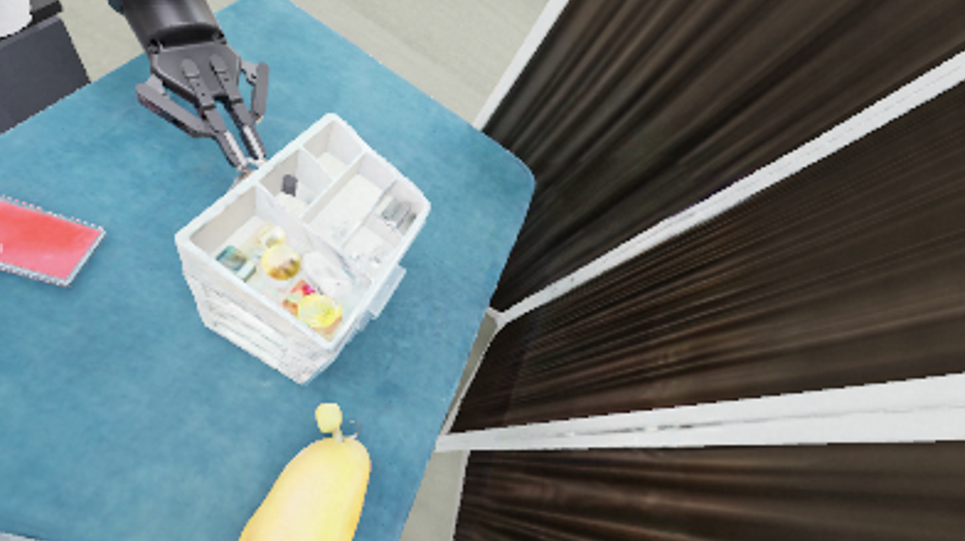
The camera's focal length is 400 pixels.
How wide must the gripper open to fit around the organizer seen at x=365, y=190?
21.7 centimeters
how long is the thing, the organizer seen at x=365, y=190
30.6 centimeters
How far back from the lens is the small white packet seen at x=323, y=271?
39.1 centimeters
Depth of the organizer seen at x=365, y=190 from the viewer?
48.1 centimeters
